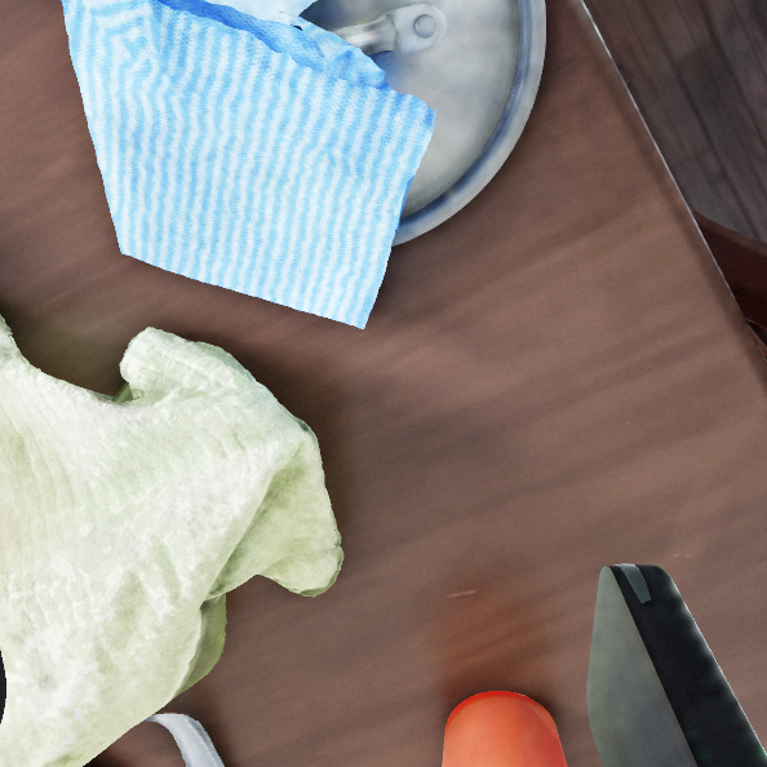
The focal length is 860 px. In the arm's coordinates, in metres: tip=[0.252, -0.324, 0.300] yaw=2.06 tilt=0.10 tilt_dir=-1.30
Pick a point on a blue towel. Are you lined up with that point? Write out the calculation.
Blue towel: at (311, 216)
Going straight down, the gripper lands at: (388, 166)
Gap right in the image: about -0.034 m
Gap up in the image: about -0.030 m
Image right, in the arm's axes = (cos(yaw), sin(yaw)) = (cos(2.06), sin(2.06)) = (-0.470, 0.883)
Image up, in the arm's axes = (-sin(yaw), cos(yaw)) = (-0.883, -0.470)
Move = gap right * image right + gap up * image up = -0.034 * (-0.470, 0.883) + (-0.030) * (-0.883, -0.470) = (0.042, -0.016) m
New position = tip + move = (0.252, -0.324) + (0.042, -0.016) = (0.294, -0.340) m
Length of the move = sqrt(0.042^2 + (-0.016)^2) = 0.045 m
Lined up (within 0.02 m)? 0.045 >= 0.02, so no
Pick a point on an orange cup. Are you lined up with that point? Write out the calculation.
Orange cup: at (491, 761)
Going straight down, the gripper lands at: (388, 166)
Gap right in the image: about 0.056 m
Gap up in the image: about -0.298 m
Image right, in the arm's axes = (cos(yaw), sin(yaw)) = (cos(2.06), sin(2.06)) = (-0.470, 0.883)
Image up, in the arm's axes = (-sin(yaw), cos(yaw)) = (-0.883, -0.470)
Move = gap right * image right + gap up * image up = 0.056 * (-0.470, 0.883) + (-0.298) * (-0.883, -0.470) = (0.237, 0.190) m
New position = tip + move = (0.252, -0.324) + (0.237, 0.190) = (0.489, -0.134) m
Length of the move = sqrt(0.237^2 + 0.190^2) = 0.304 m
Lined up (within 0.02 m)? 0.304 >= 0.02, so no
